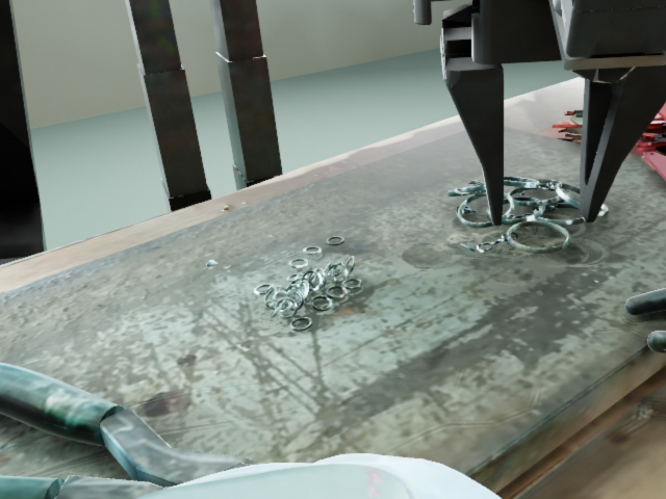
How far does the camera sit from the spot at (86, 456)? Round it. 0.20 m
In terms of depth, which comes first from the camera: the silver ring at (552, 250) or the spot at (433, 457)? the spot at (433, 457)
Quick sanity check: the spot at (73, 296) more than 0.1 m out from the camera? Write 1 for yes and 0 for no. 1
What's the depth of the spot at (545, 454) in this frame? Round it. 0.21 m
